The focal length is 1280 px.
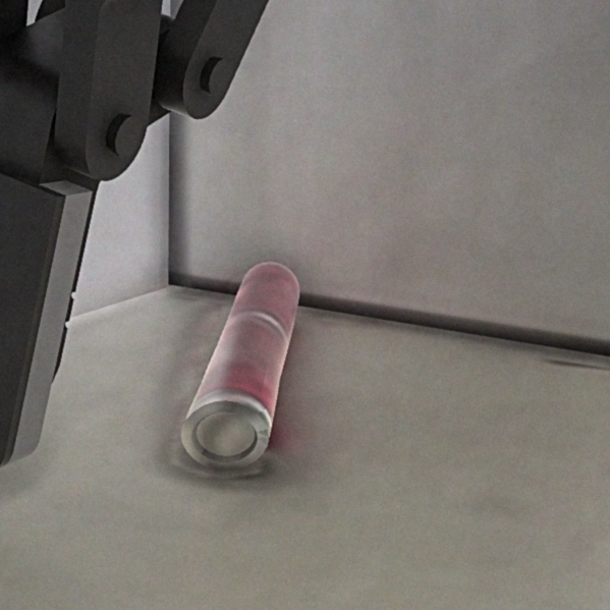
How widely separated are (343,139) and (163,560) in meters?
0.127

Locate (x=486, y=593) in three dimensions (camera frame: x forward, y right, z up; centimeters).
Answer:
(14.1, 2.0, -3.1)

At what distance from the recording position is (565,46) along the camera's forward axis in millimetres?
228

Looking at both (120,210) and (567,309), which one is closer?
(567,309)

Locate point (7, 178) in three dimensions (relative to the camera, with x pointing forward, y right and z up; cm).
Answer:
(14.6, -3.4, 1.5)

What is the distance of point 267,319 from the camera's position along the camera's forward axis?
215mm

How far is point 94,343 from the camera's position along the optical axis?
23.8 centimetres

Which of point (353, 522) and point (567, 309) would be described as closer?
point (353, 522)

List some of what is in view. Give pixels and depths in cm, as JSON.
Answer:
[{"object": "red cylinder", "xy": [219, 421], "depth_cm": 17.3}]

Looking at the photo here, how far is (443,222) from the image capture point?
0.809 ft

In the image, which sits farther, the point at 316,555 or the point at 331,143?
the point at 331,143

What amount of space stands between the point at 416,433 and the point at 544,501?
3.0 cm

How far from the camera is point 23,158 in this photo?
14.6 centimetres

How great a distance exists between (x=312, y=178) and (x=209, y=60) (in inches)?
4.03

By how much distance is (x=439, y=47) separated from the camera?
0.789 ft

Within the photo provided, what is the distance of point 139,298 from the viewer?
0.899 feet

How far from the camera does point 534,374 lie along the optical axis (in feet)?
0.736

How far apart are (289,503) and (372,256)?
0.326 ft
